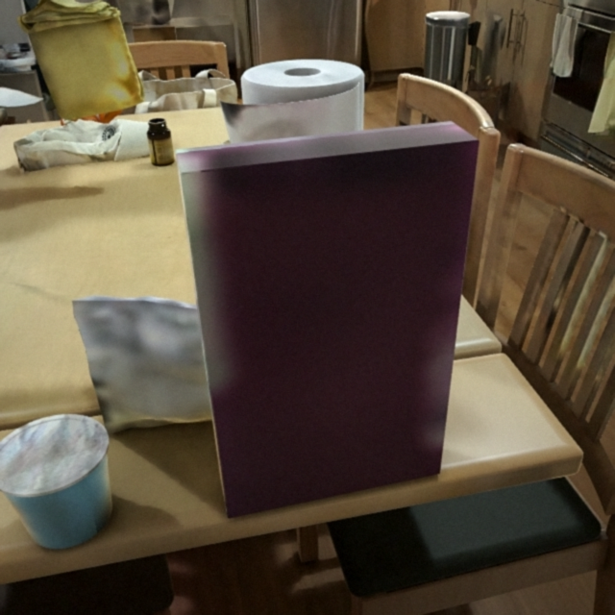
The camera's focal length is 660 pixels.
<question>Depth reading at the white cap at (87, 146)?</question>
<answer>52.8 inches</answer>
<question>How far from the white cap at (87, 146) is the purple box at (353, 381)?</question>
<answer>40.2 inches</answer>
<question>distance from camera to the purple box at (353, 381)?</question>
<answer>20.9 inches</answer>
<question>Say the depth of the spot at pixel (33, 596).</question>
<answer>33.4 inches</answer>
